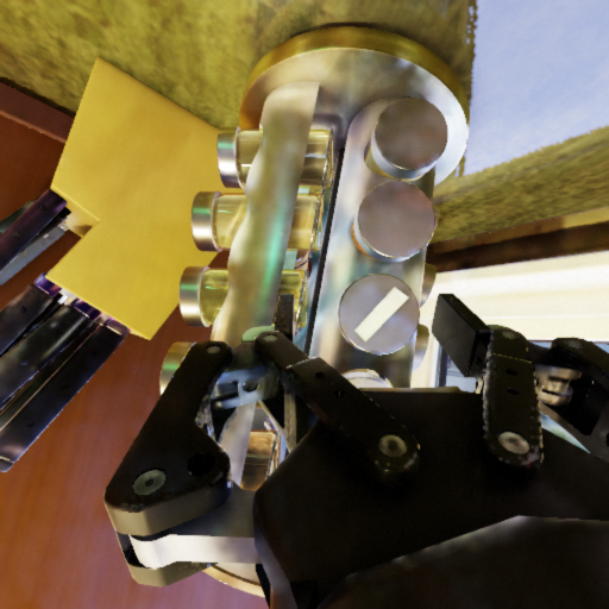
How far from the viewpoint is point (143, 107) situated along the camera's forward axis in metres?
0.294

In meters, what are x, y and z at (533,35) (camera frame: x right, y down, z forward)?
(0.139, -0.163, 0.207)

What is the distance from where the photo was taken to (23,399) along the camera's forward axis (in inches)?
10.79

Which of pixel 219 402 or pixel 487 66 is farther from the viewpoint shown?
pixel 487 66

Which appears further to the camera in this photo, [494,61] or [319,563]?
[494,61]

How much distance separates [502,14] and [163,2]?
0.698 ft

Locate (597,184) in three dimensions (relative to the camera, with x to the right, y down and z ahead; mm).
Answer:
(279, -114, 326)

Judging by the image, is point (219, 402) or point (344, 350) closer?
point (219, 402)

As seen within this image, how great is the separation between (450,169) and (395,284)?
0.177 metres

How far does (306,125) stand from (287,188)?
47 millimetres

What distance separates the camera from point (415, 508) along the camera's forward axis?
0.213 ft

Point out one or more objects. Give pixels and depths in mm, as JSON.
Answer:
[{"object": "knife", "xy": [19, 232], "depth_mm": 245}, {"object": "jar", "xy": [209, 293], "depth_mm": 226}]

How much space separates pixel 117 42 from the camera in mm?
262

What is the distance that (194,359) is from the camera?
0.343 ft

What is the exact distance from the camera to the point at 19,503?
32.0 cm

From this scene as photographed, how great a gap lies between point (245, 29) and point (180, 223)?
0.507ft

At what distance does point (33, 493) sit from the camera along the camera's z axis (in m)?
0.326

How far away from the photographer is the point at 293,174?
0.732 ft
